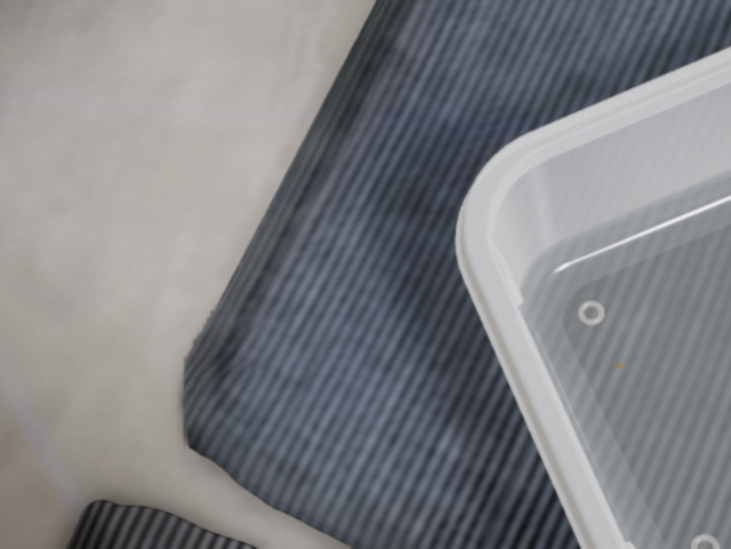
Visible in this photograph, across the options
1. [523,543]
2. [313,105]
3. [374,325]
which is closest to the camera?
[523,543]

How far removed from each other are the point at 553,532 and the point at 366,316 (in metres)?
0.064

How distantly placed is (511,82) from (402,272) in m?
0.055

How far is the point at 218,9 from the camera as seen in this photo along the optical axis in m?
0.317

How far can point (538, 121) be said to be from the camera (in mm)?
284

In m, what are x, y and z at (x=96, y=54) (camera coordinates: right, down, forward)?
(-0.073, -0.059, 0.319)

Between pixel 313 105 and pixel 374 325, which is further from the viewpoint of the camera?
pixel 313 105

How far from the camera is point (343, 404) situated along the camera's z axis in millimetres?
267

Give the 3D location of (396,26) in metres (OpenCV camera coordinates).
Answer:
(0.008, -0.062, 0.300)

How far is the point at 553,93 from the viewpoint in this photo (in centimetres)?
28.6

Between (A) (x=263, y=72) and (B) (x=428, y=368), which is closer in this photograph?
(B) (x=428, y=368)

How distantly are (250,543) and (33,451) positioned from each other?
0.059 meters

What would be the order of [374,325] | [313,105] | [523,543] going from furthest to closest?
[313,105] → [374,325] → [523,543]

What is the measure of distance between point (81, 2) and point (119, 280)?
86 millimetres

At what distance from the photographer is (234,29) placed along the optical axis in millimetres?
314

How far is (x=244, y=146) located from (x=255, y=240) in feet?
0.089

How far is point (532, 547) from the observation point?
0.815 ft

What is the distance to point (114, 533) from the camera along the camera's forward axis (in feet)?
0.866

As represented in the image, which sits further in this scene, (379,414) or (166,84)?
(166,84)

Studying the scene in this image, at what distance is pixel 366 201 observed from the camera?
284 millimetres

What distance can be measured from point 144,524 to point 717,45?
6.84 inches

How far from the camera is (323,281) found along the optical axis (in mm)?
278

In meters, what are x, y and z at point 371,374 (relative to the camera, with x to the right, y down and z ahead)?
(0.001, 0.023, 0.268)
